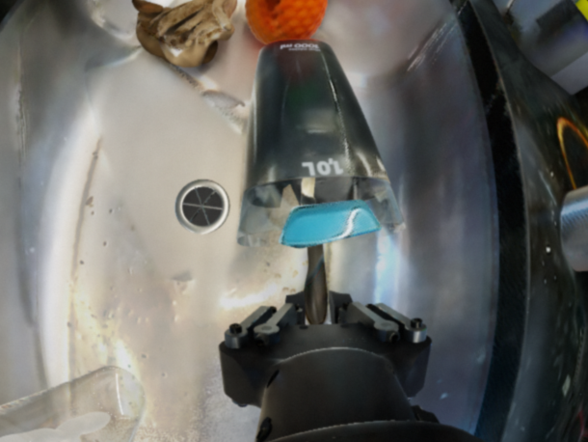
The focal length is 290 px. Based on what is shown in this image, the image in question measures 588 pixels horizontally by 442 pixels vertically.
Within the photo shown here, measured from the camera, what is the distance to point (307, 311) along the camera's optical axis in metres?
0.22

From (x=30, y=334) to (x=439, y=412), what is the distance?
31.8 cm

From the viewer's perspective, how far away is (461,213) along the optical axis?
0.537ft

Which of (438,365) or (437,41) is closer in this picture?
(438,365)

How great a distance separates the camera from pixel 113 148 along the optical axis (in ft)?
0.72

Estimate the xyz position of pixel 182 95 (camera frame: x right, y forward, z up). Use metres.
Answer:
(-0.104, 0.242, 0.118)

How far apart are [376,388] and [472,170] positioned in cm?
14.9

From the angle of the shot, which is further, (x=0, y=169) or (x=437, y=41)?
(x=437, y=41)

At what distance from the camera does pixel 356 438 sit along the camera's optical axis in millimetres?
34

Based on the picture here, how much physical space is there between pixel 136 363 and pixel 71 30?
0.31 metres

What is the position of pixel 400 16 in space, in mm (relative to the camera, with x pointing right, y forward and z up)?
(114, 242, 215)

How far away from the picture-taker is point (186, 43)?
19.8 cm

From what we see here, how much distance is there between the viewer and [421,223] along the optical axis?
202 mm

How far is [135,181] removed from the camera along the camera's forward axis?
0.723ft

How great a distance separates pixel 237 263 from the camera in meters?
0.23

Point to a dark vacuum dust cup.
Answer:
(327,179)

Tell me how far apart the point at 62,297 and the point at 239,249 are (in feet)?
0.54
